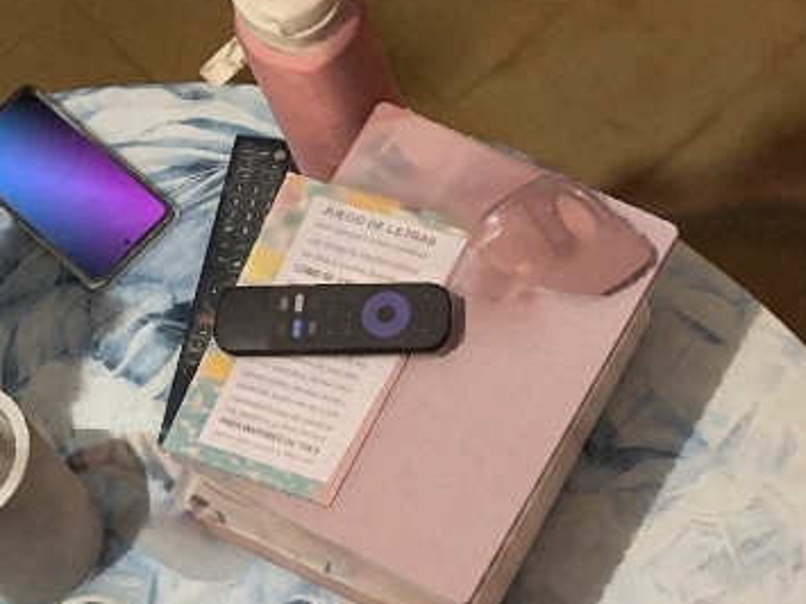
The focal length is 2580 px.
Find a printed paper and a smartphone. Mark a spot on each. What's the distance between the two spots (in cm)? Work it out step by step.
Printed paper: at (330, 421), depth ≈ 149.0 cm
Smartphone: at (107, 230), depth ≈ 170.4 cm
Difference in the image plane ≈ 19.0 cm
Depth difference = 170.4 - 149.0 = 21.4 cm
Distance = √(difference in the image plane² + depth difference²) = √(19.0² + 21.4²) = 28.6 cm
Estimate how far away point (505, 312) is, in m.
1.50
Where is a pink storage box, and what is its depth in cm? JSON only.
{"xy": [530, 359], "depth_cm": 148.0}
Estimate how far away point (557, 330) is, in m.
1.48
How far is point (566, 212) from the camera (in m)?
1.50
